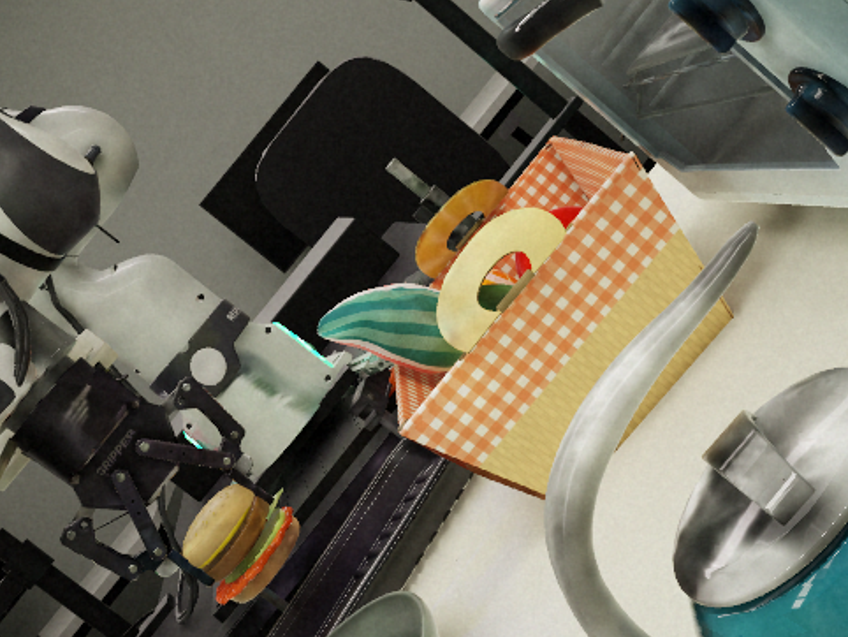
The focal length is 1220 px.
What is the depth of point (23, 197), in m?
0.85
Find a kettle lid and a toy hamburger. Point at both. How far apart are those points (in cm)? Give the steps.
Kettle lid: at (787, 486), depth ≈ 27.7 cm
Toy hamburger: at (261, 539), depth ≈ 85.4 cm
Difference across the image ≈ 24.9 cm
Depth difference = 85.4 - 27.7 = 57.7 cm
Distance = √(difference across the image² + depth difference²) = √(24.9² + 57.7²) = 62.8 cm
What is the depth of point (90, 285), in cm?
117.8
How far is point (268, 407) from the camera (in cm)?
118.9
